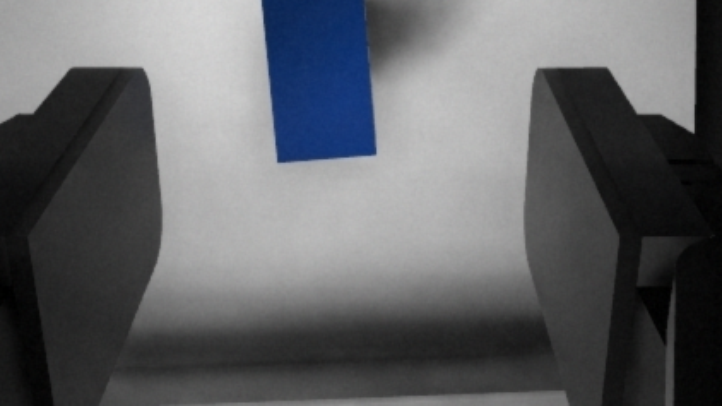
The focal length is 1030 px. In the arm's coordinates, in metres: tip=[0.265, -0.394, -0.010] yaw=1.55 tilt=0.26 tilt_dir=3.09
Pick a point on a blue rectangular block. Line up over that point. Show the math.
Blue rectangular block: pixel (337, 50)
Spot straight below the gripper: (346, 138)
Error right in the image ≈ 0.000 m
Error up in the image ≈ 0.011 m
Image right, in the arm's axes = (cos(yaw), sin(yaw)) = (cos(1.55), sin(1.55)) = (0.021, 1.000)
Image up, in the arm's axes = (-sin(yaw), cos(yaw)) = (-1.000, 0.021)
Move = error right * image right + error up * image up = 0.000 * (0.021, 1.000) + 0.011 * (-1.000, 0.021) = (-0.011, 0.000) m
Goal = tip + move = (0.265, -0.394) + (-0.011, 0.000) = (0.254, -0.394) m
Distance to move = sqrt((-0.011)^2 + 0.000^2) = 0.011 m
Lined up before moving (within 0.02 m)? 0.011 < 0.02, so yes
